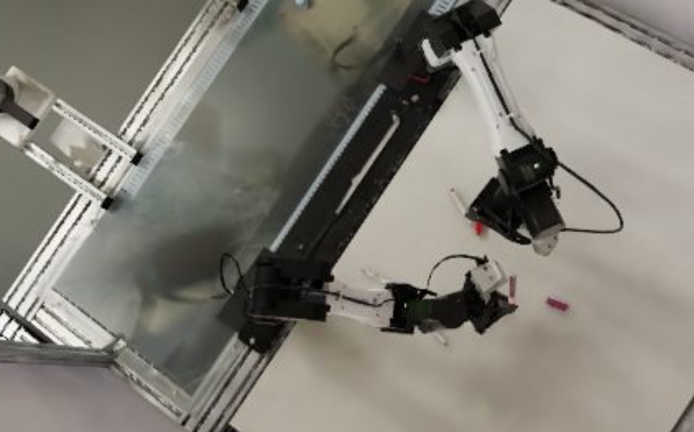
Input: Can you tell how far pixel [606, 51] is from the camera (meters)? Tell me briefly.
Output: Looks like 1.52 m.
Input: the depth at pixel [64, 214] (meters)? Tell me briefly.
Output: Depth: 1.64 m.
Input: depth of pixel [676, 307]
In meters, please. Tell me briefly.
Output: Pixel [676, 307] sits about 1.38 m away.
Input: what is distance of pixel [329, 17] to the camera
In meters, please. Tell me briefly.
Output: Roughly 1.64 m from the viewpoint.
Input: Let me know the depth of pixel [129, 273]. In meters, please. Tell me briefly.
Output: The depth is 1.58 m.
